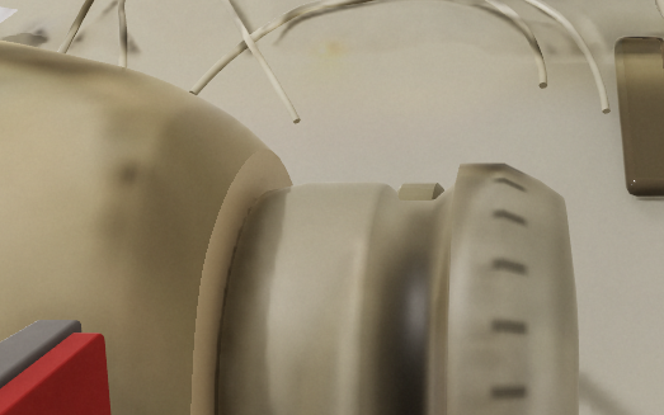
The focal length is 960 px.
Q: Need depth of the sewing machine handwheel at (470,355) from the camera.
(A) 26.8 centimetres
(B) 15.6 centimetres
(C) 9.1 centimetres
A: B
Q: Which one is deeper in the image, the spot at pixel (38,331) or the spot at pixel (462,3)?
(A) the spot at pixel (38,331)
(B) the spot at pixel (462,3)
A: B
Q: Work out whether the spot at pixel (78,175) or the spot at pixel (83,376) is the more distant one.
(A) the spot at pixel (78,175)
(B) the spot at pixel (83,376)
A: A
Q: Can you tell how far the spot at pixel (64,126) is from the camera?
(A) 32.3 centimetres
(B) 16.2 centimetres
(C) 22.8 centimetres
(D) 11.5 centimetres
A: B
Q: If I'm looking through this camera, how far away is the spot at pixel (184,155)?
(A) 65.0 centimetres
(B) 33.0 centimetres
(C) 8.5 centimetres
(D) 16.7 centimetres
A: D
